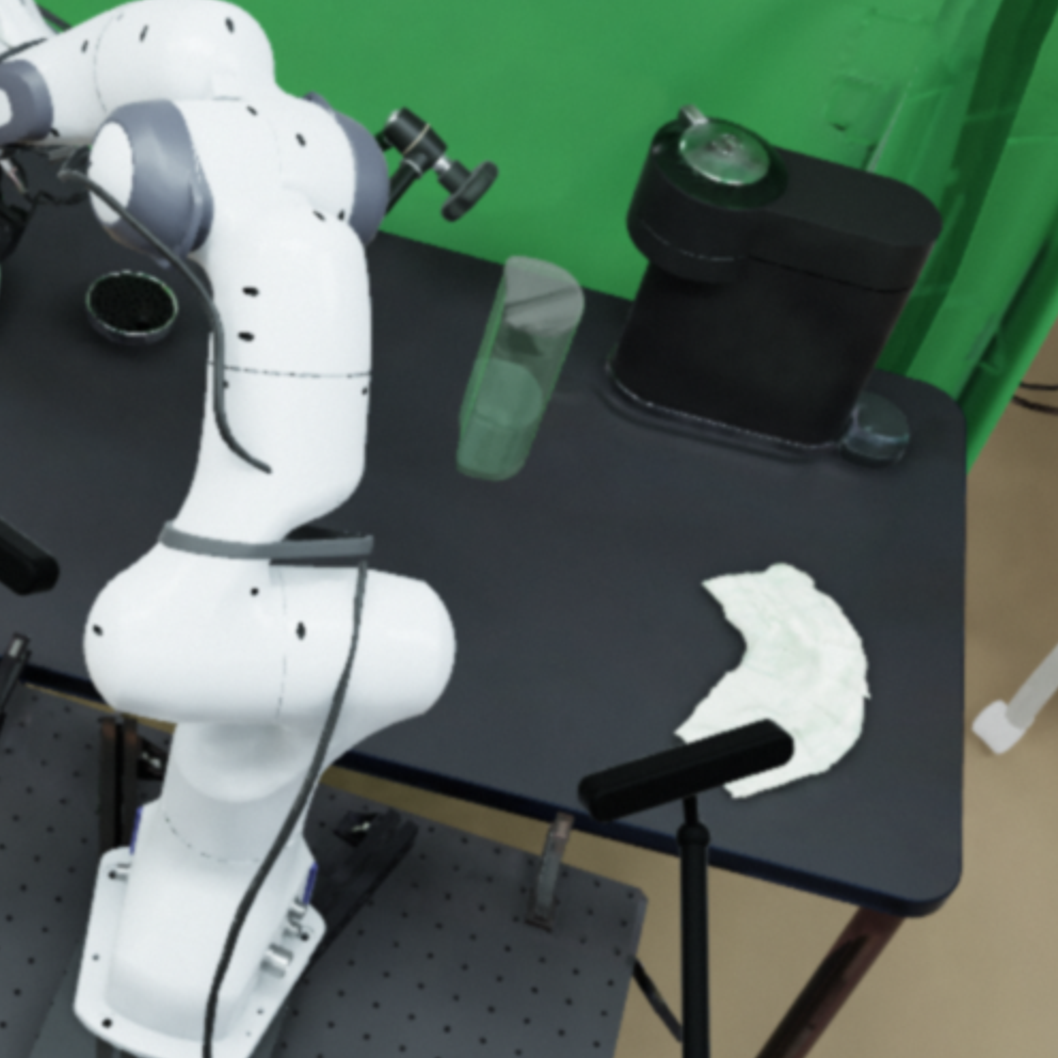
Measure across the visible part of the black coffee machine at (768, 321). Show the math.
Actual size ~ 31.1 cm
Edge pixels: (737, 439), (813, 155)
Size in pixels = sqrt((813 - 737)**2 + (439 - 155)**2) = 294 px
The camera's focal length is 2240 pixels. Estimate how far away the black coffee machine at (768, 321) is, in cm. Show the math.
Depth = focal length * actual size / size in pixels = 2240 * 31.1 / 294 = 237.0 cm
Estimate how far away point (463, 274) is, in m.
2.427
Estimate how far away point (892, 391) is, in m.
2.448
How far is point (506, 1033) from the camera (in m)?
1.812
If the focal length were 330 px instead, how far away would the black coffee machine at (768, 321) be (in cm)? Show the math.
Depth = focal length * actual size / size in pixels = 330 * 31.1 / 294 = 34.9 cm
